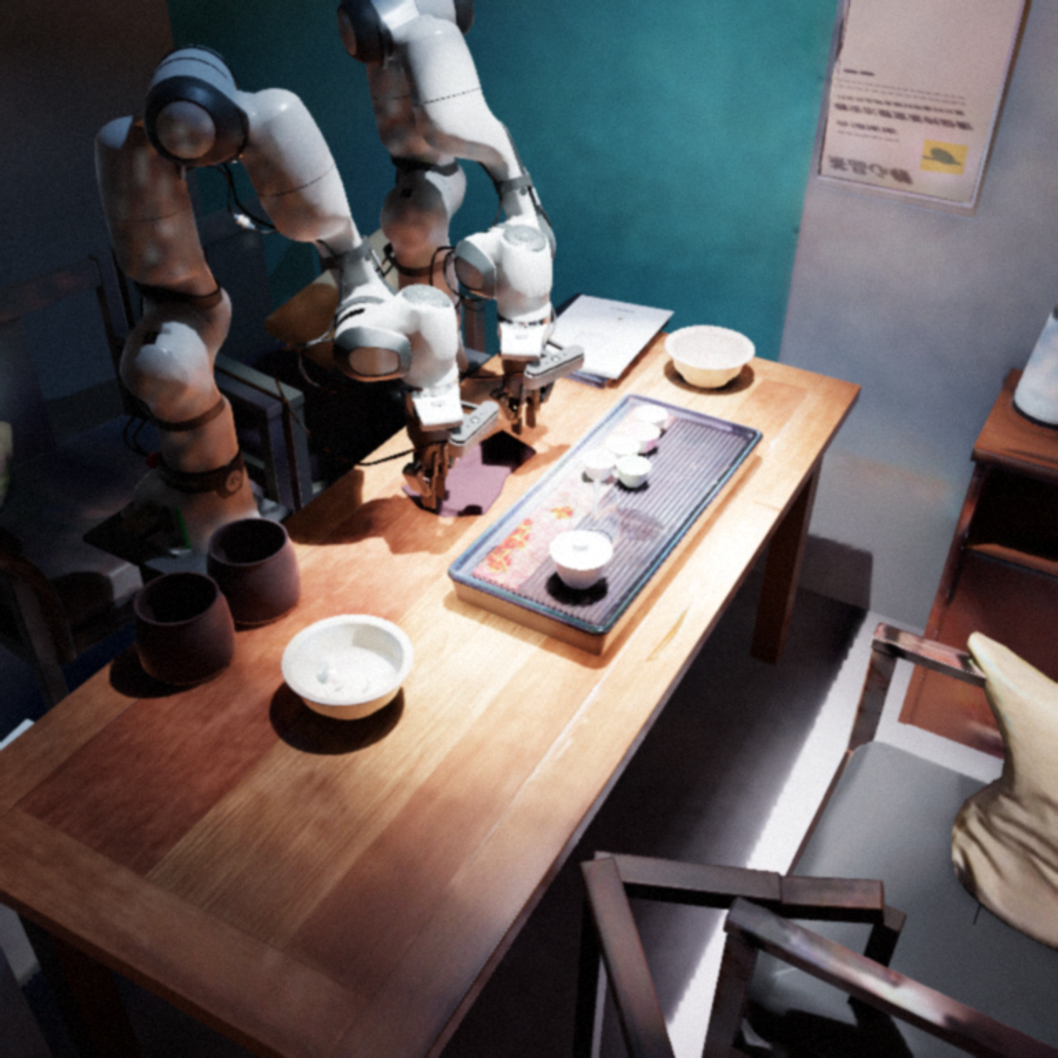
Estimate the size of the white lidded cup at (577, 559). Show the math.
True size ~ 8.5 cm
Edge pixels: (556, 567), (611, 547)
Size in the image = sqrt((611 - 556)**2 + (567 - 547)**2) = 59 px
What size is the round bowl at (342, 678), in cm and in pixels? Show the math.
True size ~ 16.0 cm
Edge pixels: (307, 704), (389, 622)
Size in the image = sqrt((389 - 307)**2 + (704 - 622)**2) = 116 px
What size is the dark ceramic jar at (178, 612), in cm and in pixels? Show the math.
True size ~ 15.4 cm
Edge pixels: (169, 573), (196, 681)
Size in the image = sqrt((196 - 169)**2 + (681 - 573)**2) = 111 px
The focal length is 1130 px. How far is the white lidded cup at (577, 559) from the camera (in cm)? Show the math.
Distance = focal length * true size / size in the image = 1130 * 8.5 / 59 = 162.8 cm
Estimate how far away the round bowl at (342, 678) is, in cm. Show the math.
Distance = focal length * true size / size in the image = 1130 * 16.0 / 116 = 155.9 cm
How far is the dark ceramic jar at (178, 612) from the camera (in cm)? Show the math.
Distance = focal length * true size / size in the image = 1130 * 15.4 / 111 = 156.8 cm
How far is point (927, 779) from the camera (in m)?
1.681
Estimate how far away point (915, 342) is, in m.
2.286
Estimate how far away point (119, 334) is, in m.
2.399
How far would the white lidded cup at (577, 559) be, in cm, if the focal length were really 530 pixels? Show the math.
Distance = focal length * true size / size in the image = 530 * 8.5 / 59 = 76.4 cm
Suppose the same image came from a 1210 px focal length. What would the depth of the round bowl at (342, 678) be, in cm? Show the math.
Distance = focal length * true size / size in the image = 1210 * 16.0 / 116 = 166.9 cm
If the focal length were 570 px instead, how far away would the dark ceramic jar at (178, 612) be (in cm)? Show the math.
Distance = focal length * true size / size in the image = 570 * 15.4 / 111 = 79.1 cm
